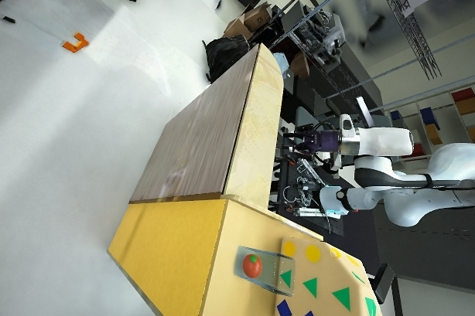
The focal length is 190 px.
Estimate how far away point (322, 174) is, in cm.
133.4
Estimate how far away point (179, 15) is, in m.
1.916
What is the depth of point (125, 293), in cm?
109.2
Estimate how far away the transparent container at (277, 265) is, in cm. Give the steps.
Physical size: about 11.9 cm
Edge pixels: (233, 264), (294, 276)
Size in the image = sqrt((294 - 233)^2 + (276 - 264)^2) = 62 px
Depth = focal length * physical size / size in the image = 190 * 11.9 / 62 = 36.5 cm
